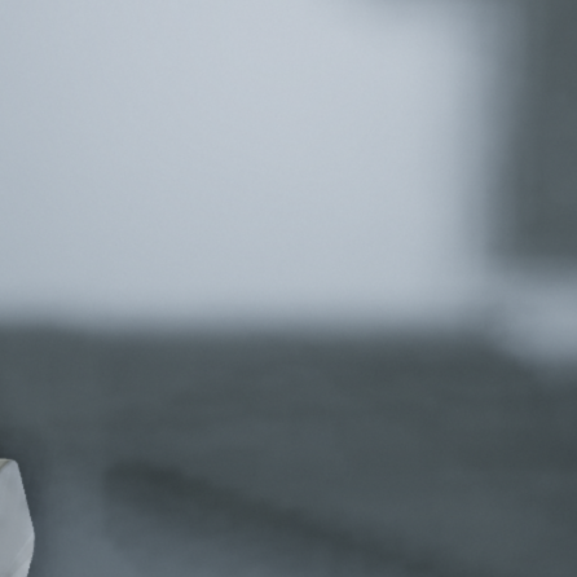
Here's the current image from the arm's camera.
Question: What's the approach-axis offset to the spot at (x=258, y=408) from the fingertips? (Unit: m) Round it. Just the number.
Answer: 0.01

Question: What's the move from fingertips to the spot at (x=422, y=35), per gripper axis? (Unit: m) Round it. Just the number. Count right and up and forward as positive.
Answer: 0.00, 0.05, 0.02

Question: what correction lines the end effector up with the spot at (x=258, y=408)? horizontal and vertical
(Unit: m) Round it. Just the number. Positive means right and up.
Answer: -0.02, 0.00

